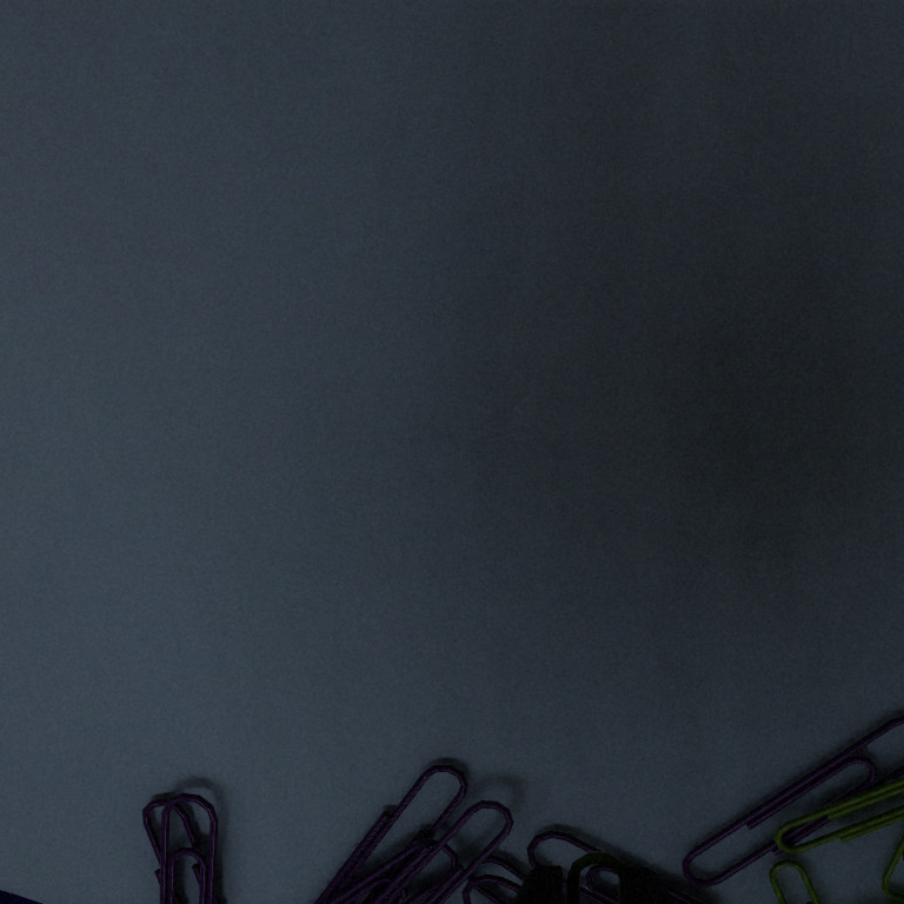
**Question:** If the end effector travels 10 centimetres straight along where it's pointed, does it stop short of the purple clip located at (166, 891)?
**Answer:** no

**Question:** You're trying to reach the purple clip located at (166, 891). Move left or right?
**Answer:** left

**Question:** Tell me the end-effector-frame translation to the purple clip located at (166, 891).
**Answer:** left by 7.2 centimetres, down by 5.1 centimetres and forward by 5.4 centimetres

